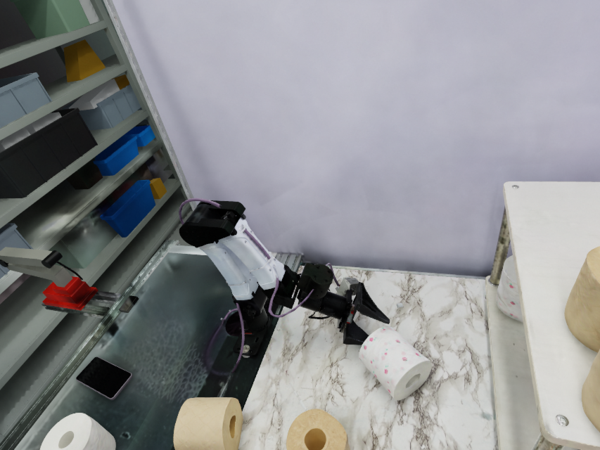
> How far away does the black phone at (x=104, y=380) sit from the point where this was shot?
Looks like 97.1 centimetres.
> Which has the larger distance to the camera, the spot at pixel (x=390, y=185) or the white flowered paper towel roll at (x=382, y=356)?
It's the spot at pixel (x=390, y=185).
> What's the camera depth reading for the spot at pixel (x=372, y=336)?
About 81.6 centimetres.
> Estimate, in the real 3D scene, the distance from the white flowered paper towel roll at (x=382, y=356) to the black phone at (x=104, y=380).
approx 74.6 centimetres
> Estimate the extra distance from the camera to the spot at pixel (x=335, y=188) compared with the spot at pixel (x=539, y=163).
About 20.4 centimetres.
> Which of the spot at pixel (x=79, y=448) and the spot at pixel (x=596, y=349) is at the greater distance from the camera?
The spot at pixel (x=79, y=448), it's more distant.
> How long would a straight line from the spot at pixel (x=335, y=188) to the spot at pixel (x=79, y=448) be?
Estimated: 84.6 centimetres.
